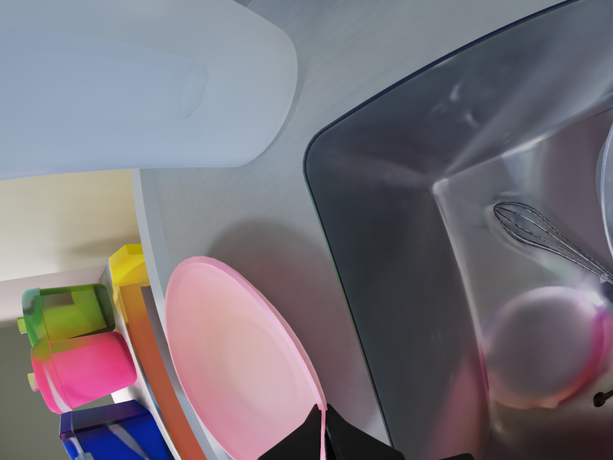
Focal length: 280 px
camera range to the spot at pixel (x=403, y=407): 16 cm
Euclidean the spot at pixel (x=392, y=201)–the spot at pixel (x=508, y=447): 42 cm
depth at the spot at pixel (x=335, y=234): 17 cm
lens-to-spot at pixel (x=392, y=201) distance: 25 cm
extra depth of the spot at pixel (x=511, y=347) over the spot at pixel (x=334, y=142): 14 cm
